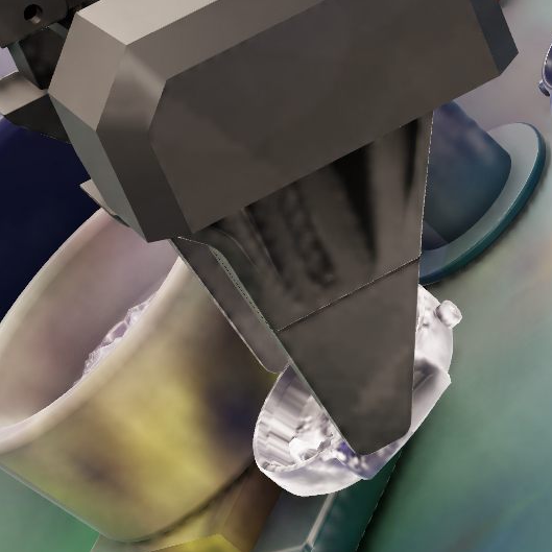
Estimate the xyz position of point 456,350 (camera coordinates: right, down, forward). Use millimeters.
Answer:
(42, 17, 589)

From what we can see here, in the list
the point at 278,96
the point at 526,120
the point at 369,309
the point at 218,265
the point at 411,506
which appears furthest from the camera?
the point at 526,120

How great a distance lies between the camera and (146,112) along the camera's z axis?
35.5 cm

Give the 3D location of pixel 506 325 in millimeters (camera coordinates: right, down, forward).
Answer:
(52, 11, 579)

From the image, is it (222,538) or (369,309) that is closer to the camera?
(369,309)

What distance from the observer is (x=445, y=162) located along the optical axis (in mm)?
610

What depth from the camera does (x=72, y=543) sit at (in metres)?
0.680

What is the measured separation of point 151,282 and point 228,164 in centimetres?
26.8

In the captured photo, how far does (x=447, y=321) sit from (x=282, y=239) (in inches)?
2.12

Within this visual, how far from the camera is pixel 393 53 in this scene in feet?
1.190

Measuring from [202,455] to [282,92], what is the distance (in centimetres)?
21.8

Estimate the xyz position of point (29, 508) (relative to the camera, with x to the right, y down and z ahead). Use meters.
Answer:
(-0.070, 0.066, 0.718)

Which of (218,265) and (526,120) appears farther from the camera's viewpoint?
(526,120)

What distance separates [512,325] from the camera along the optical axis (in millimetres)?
577

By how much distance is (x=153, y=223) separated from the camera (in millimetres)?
362

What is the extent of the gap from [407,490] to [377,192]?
0.152 meters

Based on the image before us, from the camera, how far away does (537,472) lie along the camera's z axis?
52.6 cm

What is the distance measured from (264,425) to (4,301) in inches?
7.93

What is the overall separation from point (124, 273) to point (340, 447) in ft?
0.586

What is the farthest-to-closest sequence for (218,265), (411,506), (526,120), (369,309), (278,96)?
(526,120) → (411,506) → (218,265) → (369,309) → (278,96)

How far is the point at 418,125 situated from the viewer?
0.417m

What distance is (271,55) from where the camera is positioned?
35.8cm

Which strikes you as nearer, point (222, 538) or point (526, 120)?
point (222, 538)
